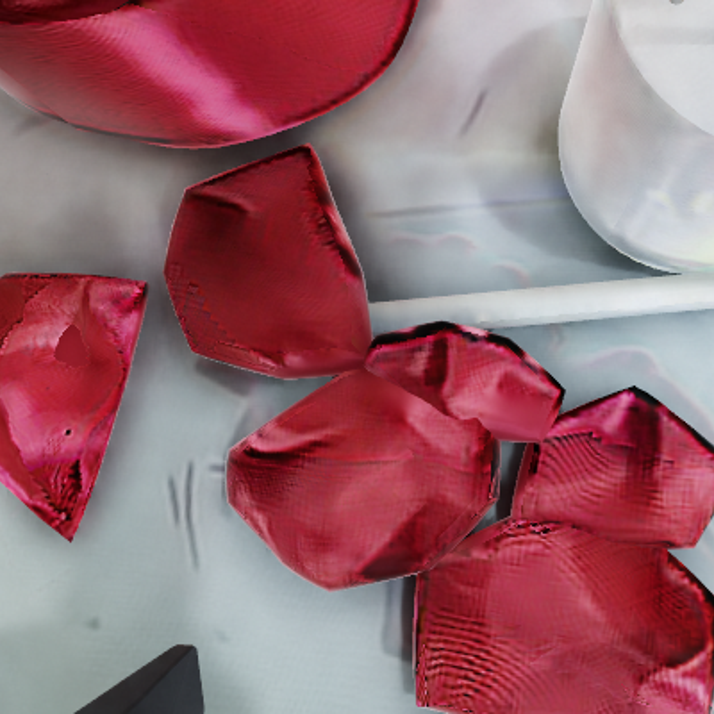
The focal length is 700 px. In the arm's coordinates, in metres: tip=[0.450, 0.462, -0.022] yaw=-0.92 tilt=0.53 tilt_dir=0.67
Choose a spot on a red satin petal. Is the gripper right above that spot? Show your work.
Red satin petal: at (27, 422)
Going straight down, the gripper lands at: (472, 650)
Offset right in the image ≈ -0.092 m
Offset up in the image ≈ 0.038 m
Image right, in the arm's axes = (cos(yaw), sin(yaw)) = (cos(-0.92), sin(-0.92)) = (0.606, -0.796)
Image up, in the arm's axes = (-sin(yaw), cos(yaw)) = (0.796, 0.606)
Move = offset right · image right + offset up · image up = -0.092 · (0.606, -0.796) + 0.038 · (0.796, 0.606) = (-0.026, 0.096) m
Goal = tip + move = (0.450, 0.462) + (-0.026, 0.096) = (0.424, 0.558) m
Length of the move = √((-0.026)² + 0.096²) = 0.099 m
Lined up (within 0.02 m)? 0.099 ≥ 0.02, so no
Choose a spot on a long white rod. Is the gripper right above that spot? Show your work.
Long white rod: at (632, 291)
Going straight down, the gripper lands at: (472, 650)
Offset right in the image ≈ 0.031 m
Offset up in the image ≈ 0.070 m
Image right, in the arm's axes = (cos(yaw), sin(yaw)) = (cos(-0.92), sin(-0.92)) = (0.606, -0.796)
Image up, in the arm's axes = (-sin(yaw), cos(yaw)) = (0.796, 0.606)
Move = offset right · image right + offset up · image up = 0.031 · (0.606, -0.796) + 0.070 · (0.796, 0.606) = (0.075, 0.018) m
Goal = tip + move = (0.450, 0.462) + (0.075, 0.018) = (0.525, 0.480) m
Length of the move = √(0.075² + 0.018²) = 0.077 m
Lined up (within 0.02 m)? 0.077 ≥ 0.02, so no
